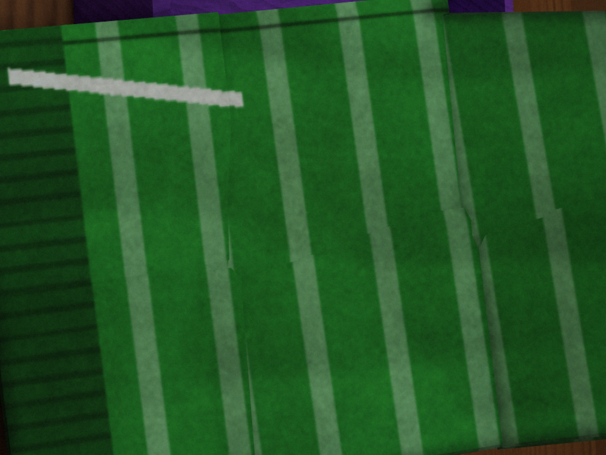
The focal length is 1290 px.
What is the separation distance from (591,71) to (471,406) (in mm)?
116

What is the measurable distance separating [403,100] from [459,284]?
0.210 feet

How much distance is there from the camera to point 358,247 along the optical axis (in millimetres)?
421

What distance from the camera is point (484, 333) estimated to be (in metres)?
0.424

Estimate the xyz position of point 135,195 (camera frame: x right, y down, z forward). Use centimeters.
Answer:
(-5.3, -1.0, 40.9)

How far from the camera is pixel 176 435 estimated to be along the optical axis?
411mm

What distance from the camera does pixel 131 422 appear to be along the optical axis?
16.09 inches

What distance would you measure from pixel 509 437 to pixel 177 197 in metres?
0.134

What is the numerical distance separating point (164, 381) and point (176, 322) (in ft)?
0.063

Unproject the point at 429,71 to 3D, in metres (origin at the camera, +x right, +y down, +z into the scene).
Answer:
(0.042, -0.052, 0.430)

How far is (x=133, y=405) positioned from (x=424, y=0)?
0.165 meters

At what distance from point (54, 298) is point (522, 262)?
151 mm

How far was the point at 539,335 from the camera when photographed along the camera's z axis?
418 millimetres

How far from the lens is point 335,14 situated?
427 mm

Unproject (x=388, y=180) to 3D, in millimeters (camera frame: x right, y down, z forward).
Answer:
(28, -16, 424)

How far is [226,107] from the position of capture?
1.368ft

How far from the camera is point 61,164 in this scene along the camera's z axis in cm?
40.5

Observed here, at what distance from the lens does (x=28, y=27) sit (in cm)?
42.9
